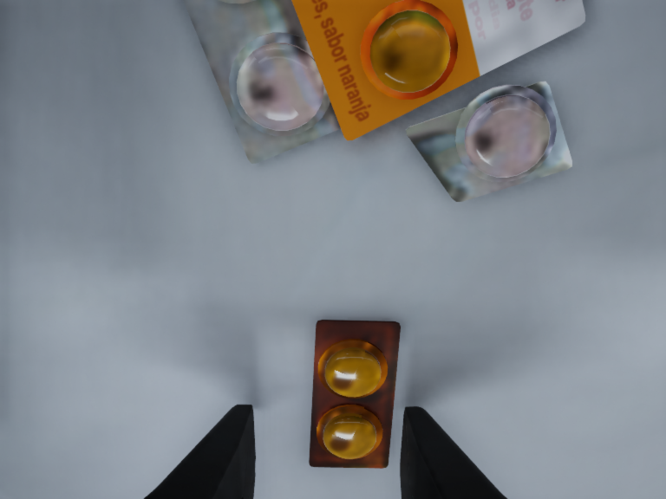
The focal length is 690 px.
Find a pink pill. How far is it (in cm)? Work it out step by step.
Position in the image: (518, 140)
Endpoints: (424, 160), (559, 119)
Size in pixels = √((559 - 424)² + (160 - 119)²) = 141 px
Physical size ≈ 2.0 cm
Distance = focal length × physical size / size in pixels = 690 × 2.0 / 141 = 9.8 cm
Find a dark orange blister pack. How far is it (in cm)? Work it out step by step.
Position in the image: (365, 439)
Endpoints: (312, 392), (394, 396)
Size in pixels = √((394 - 312)² + (396 - 392)²) = 82 px
Physical size ≈ 1.4 cm
Distance = focal length × physical size / size in pixels = 690 × 1.4 / 82 = 11.8 cm
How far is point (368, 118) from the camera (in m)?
0.095
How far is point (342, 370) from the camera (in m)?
0.114
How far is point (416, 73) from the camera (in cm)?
9.0
